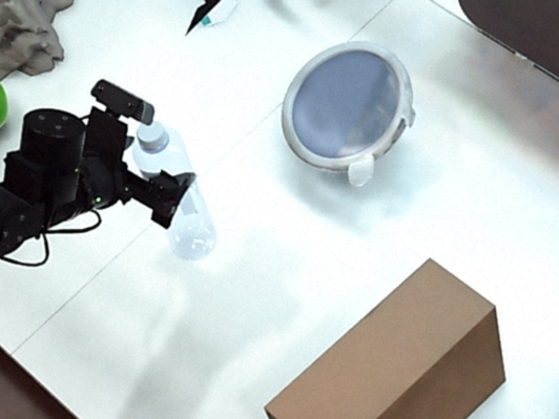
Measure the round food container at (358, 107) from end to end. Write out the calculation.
Actual size ≈ 16.3 cm
Edges: (305, 162), (392, 52)
Size in the image = √((392 - 305)² + (162 - 52)²) = 140 px
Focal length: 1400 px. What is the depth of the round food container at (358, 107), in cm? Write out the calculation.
Distance from the camera = focal length · actual size / size in the image = 1400 · 16.3 / 140 = 163.0 cm
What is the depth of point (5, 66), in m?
1.856
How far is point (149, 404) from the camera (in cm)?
161.2
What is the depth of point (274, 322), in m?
1.631
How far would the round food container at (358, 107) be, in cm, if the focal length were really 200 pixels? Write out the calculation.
Distance from the camera = focal length · actual size / size in the image = 200 · 16.3 / 140 = 23.3 cm
